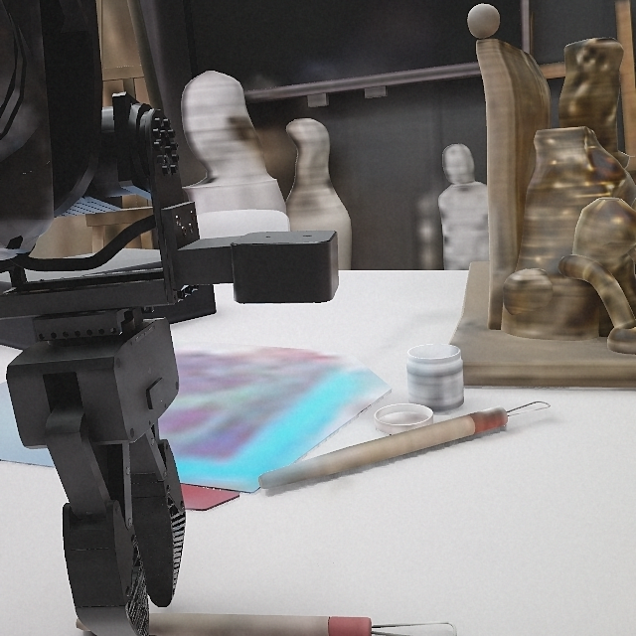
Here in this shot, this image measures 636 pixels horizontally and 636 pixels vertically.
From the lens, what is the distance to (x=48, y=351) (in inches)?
13.53

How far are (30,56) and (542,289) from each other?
0.67 metres

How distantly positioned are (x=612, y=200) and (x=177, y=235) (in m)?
0.61

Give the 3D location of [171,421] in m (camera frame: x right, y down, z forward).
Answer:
(-0.149, 0.106, 0.727)

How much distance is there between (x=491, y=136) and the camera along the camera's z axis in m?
0.82

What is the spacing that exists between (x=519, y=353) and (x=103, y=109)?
56.0 centimetres

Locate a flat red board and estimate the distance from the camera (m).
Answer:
[194, 501], 0.556 m

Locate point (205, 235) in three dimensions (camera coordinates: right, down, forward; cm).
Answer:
(-35.6, -26.2, 225.3)

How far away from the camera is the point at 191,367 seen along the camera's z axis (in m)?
0.91

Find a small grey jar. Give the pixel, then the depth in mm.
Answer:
[430,371], 686 mm

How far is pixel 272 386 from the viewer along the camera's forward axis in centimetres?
81.1

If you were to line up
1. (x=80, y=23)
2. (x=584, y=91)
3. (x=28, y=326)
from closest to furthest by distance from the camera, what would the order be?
(x=80, y=23), (x=584, y=91), (x=28, y=326)

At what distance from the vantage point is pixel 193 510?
21.48 inches

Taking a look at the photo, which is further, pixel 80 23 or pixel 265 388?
pixel 265 388

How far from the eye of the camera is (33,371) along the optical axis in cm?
33.2

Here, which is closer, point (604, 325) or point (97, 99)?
point (97, 99)

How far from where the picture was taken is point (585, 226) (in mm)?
788

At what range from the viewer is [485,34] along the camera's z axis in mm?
809

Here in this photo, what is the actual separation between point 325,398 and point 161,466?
1.190ft

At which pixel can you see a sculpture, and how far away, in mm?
(536,271), 818 mm
